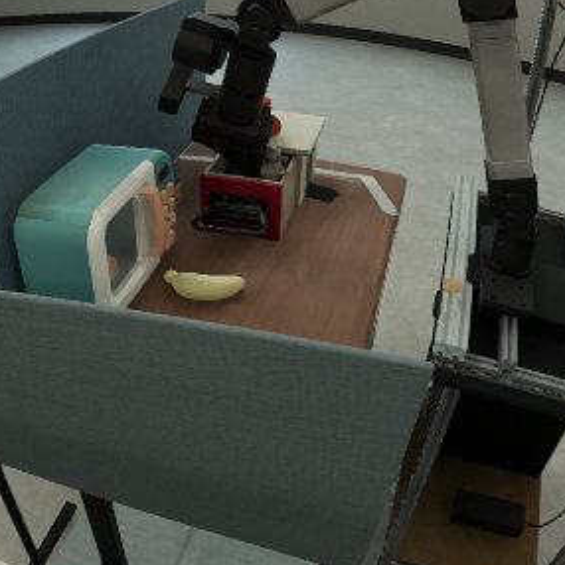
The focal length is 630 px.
Quick one: depth of the yellow banana at (212, 285)?
733 mm
Please report the distance between the lens and the toy microwave at (78, 253).
624 mm
How far is the drawer box at (297, 129) from me, looking through this camera?
952 mm
The yellow banana at (212, 285) and the toy microwave at (78, 253): distance?
172 mm
Which is nearer to us in this shot, the spot at (303, 214) or the spot at (34, 212)?
The spot at (34, 212)
